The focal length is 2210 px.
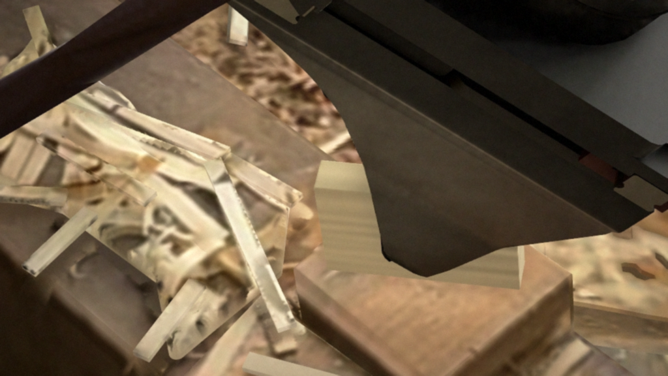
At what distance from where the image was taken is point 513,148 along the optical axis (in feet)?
1.35

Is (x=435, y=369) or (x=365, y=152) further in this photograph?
(x=435, y=369)

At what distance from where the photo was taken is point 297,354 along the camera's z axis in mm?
501

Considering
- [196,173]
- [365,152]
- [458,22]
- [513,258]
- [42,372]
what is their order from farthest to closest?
[42,372] → [196,173] → [513,258] → [365,152] → [458,22]

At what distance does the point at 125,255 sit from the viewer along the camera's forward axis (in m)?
0.54

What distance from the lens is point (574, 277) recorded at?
0.69 metres

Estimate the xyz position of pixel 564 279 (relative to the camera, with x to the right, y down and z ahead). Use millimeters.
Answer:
(52, 21, 502)

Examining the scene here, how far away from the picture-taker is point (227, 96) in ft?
1.91

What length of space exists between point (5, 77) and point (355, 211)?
22.9cm

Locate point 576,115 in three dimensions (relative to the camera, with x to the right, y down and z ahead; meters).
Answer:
(0.043, -0.013, 0.389)

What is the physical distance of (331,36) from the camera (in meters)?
0.40

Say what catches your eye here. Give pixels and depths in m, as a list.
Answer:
- wood shavings [244,169]: 0.548 m

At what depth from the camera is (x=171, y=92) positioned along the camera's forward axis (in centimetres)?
58.4

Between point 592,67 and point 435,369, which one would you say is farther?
point 435,369

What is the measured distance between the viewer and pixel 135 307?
536 millimetres

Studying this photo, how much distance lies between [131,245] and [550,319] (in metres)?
0.11

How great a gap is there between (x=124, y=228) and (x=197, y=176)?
2.2cm
